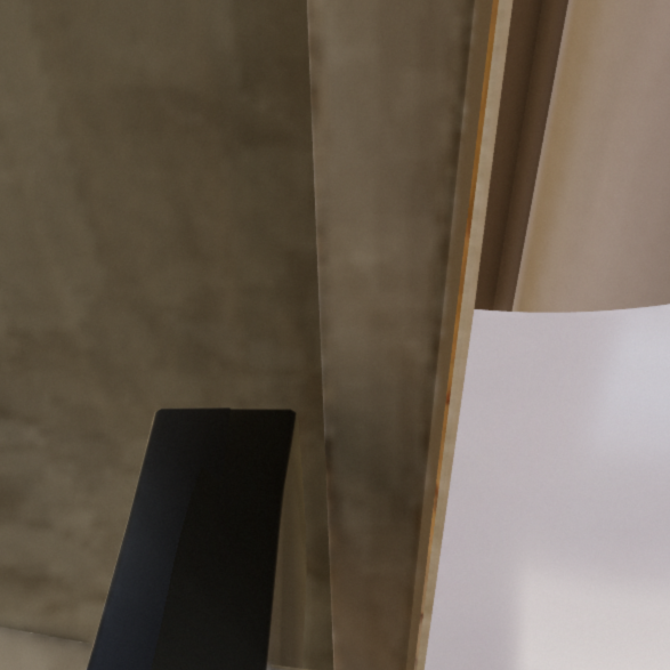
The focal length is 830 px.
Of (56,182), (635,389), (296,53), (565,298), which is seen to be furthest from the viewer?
(56,182)

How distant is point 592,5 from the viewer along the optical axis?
17.1 cm

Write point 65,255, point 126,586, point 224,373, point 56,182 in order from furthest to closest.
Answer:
point 224,373 > point 65,255 > point 56,182 > point 126,586

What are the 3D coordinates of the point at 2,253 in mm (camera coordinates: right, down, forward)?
(-127, -31, 317)

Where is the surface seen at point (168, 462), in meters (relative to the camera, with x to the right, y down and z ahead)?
(-0.013, 0.010, 0.065)

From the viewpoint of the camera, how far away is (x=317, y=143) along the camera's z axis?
2.20 inches

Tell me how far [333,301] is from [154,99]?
211 millimetres

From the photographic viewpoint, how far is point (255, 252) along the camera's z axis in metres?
0.292

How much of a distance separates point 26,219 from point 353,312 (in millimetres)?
265

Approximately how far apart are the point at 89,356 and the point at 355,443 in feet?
0.959

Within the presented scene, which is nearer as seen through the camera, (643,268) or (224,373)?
(643,268)

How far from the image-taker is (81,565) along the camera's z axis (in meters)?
0.487

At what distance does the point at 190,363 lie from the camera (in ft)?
1.118

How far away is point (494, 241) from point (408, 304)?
0.815ft

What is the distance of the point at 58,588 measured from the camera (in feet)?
1.688

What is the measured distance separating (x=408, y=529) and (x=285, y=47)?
18.3cm

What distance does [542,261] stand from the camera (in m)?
0.212

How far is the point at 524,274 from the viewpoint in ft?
0.889

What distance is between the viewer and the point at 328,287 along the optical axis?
6.5cm

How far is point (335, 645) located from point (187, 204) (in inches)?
7.90

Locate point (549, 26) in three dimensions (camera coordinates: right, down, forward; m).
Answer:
(0.063, -0.090, 0.243)

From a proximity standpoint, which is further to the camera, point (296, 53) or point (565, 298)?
point (296, 53)

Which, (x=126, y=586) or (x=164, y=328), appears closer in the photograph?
(x=126, y=586)
